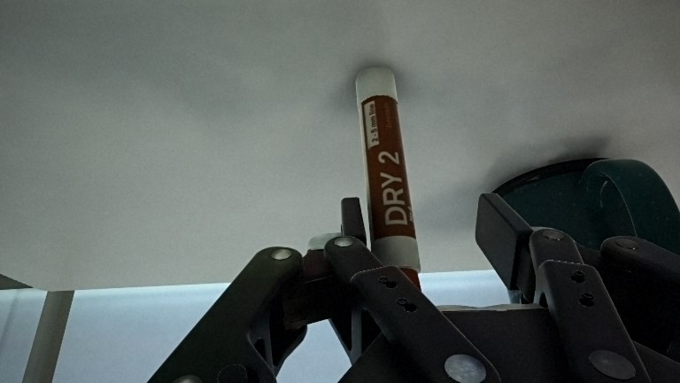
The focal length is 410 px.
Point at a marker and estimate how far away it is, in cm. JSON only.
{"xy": [375, 82], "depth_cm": 17.8}
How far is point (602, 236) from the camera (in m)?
0.243
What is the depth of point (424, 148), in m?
0.245
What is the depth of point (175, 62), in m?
0.175
